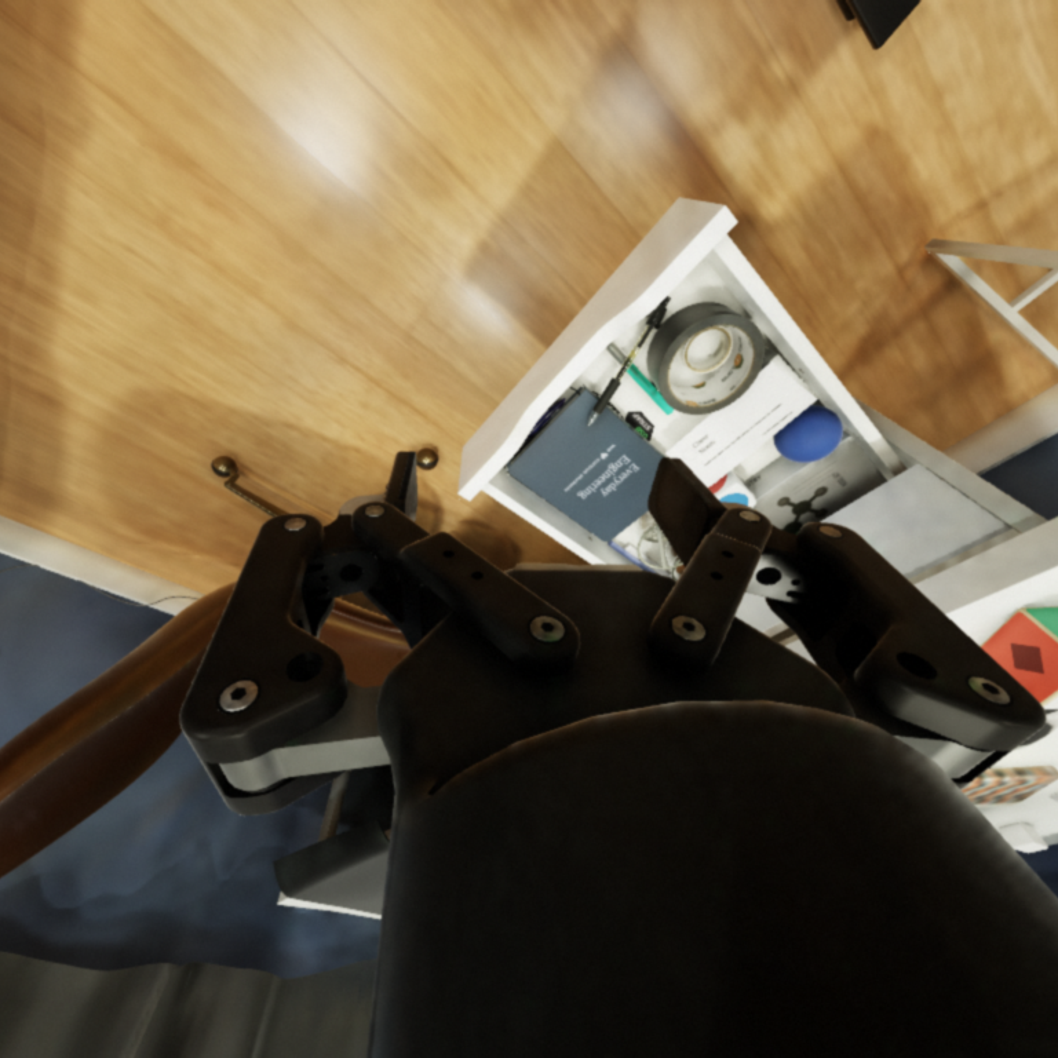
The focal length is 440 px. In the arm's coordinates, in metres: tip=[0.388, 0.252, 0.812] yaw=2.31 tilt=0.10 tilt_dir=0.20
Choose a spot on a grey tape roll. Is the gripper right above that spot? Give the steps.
Grey tape roll: at (734, 385)
Where the gripper would land: (500, 227)
Gap right in the picture ≈ 0.238 m
Gap up in the picture ≈ -0.072 m
Picture right, in the arm's axes = (cos(yaw), sin(yaw)) = (cos(2.31), sin(2.31)) = (-0.674, 0.739)
Picture up, in the arm's axes = (-sin(yaw), cos(yaw)) = (-0.739, -0.674)
Move = gap right × picture right + gap up × picture up = 0.238 × (-0.674, 0.739) + (-0.072) × (-0.739, -0.674) = (-0.107, 0.224) m
New position = tip + move = (0.388, 0.252) + (-0.107, 0.224) = (0.281, 0.476) m
Distance to move = √((-0.107)² + 0.224²) = 0.248 m
Lined up (within 0.02 m)? 0.248 ≥ 0.02, so no
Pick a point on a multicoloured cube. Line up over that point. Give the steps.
Multicoloured cube: at (1046, 648)
Where the gripper would land: (500, 227)
Gap right in the picture ≈ 0.411 m
Gap up in the picture ≈ -0.168 m
Picture right, in the arm's axes = (cos(yaw), sin(yaw)) = (cos(2.31), sin(2.31)) = (-0.674, 0.739)
Picture up, in the arm's axes = (-sin(yaw), cos(yaw)) = (-0.739, -0.674)
Move = gap right × picture right + gap up × picture up = 0.411 × (-0.674, 0.739) + (-0.168) × (-0.739, -0.674) = (-0.153, 0.417) m
New position = tip + move = (0.388, 0.252) + (-0.153, 0.417) = (0.235, 0.669) m
Distance to move = √((-0.153)² + 0.417²) = 0.444 m
Already lined up (within 0.02 m)? 0.444 ≥ 0.02, so no
